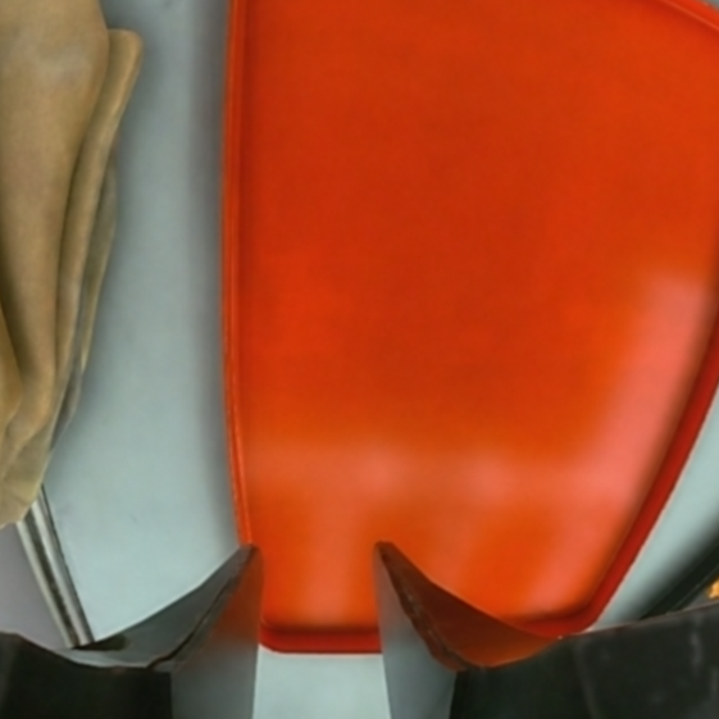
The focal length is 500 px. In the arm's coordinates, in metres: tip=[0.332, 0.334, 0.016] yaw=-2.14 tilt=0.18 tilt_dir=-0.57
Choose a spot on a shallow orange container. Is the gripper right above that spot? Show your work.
Shallow orange container: at (418, 158)
Where the gripper would land: (314, 425)
Error right in the picture ≈ 0.036 m
Error up in the picture ≈ 0.100 m
Picture right, in the arm's axes = (cos(yaw), sin(yaw)) = (cos(-2.14), sin(-2.14)) = (-0.539, -0.842)
Picture up, in the arm's axes = (-sin(yaw), cos(yaw)) = (0.842, -0.539)
Move = error right * picture right + error up * picture up = 0.036 * (-0.539, -0.842) + 0.100 * (0.842, -0.539) = (0.065, -0.084) m
Target = tip + move = (0.332, 0.334) + (0.065, -0.084) = (0.397, 0.250) m
Distance to move = sqrt(0.065^2 + (-0.084)^2) = 0.106 m
Lined up (within 0.02 m)? 0.106 >= 0.02, so no
